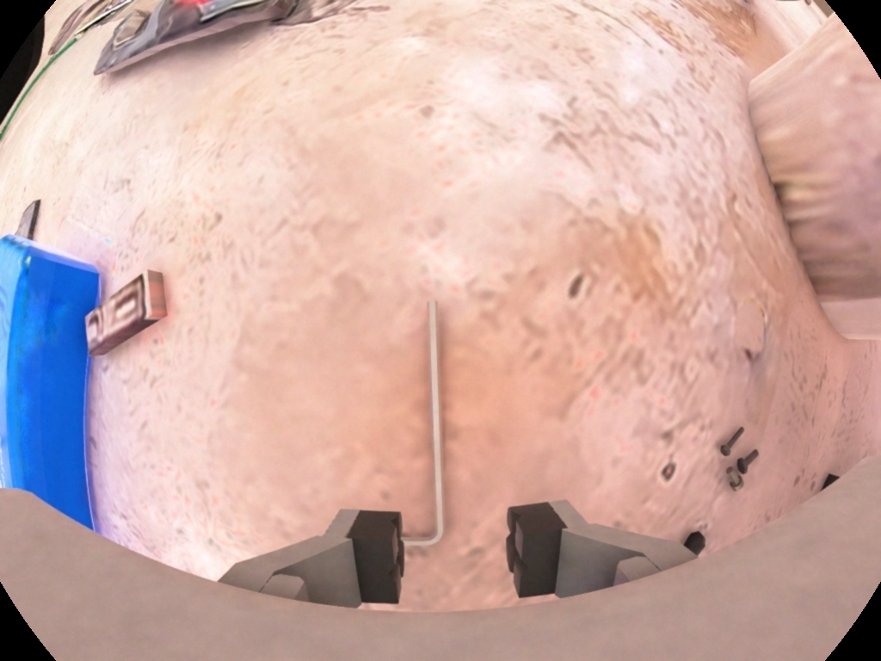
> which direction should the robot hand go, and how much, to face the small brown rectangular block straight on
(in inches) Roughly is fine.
Move 6 inches to the left and 3 inches up.
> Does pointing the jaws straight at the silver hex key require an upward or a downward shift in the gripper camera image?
Move the hand down.
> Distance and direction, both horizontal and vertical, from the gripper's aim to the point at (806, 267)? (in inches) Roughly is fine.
10 inches to the right and 4 inches up, roughly.
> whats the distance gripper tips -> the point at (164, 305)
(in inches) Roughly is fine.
Distance is 7 inches.
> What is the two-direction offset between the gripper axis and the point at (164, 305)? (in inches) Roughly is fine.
Aligning the claw with the point at (164, 305) in the gripper's frame takes 6 inches to the left and 3 inches up.
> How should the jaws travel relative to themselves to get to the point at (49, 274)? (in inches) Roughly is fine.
Go 9 inches to the left, 3 inches up and 1 inch forward.
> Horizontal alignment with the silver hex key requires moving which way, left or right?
My answer: left.
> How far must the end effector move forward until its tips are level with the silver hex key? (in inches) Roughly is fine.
Approximately 2 inches.
